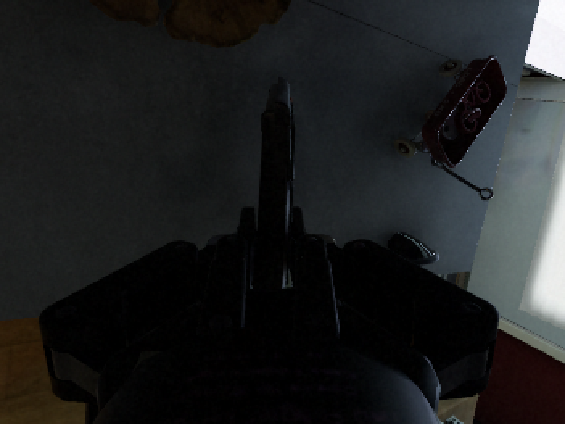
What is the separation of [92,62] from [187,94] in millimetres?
57

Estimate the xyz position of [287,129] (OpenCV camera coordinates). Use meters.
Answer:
(0.002, -0.034, 0.162)

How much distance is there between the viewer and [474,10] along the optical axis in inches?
15.07

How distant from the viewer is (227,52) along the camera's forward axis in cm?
25.7

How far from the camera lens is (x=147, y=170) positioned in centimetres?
25.2

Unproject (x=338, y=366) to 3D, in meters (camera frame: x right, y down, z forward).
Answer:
(0.009, 0.025, 0.073)

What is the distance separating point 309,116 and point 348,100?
0.040 meters

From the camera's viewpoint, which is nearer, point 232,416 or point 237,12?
point 232,416

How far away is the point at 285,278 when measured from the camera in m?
0.198

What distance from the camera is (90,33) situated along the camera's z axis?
0.211 meters

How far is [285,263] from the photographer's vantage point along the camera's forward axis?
0.187 meters

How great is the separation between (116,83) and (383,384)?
8.39 inches

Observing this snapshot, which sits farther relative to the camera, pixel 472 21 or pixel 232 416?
pixel 472 21

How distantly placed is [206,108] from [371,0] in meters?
0.162

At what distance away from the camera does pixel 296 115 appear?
0.993ft

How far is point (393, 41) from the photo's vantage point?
33.5cm

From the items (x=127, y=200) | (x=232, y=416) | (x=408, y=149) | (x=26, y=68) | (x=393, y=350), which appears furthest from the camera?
(x=408, y=149)
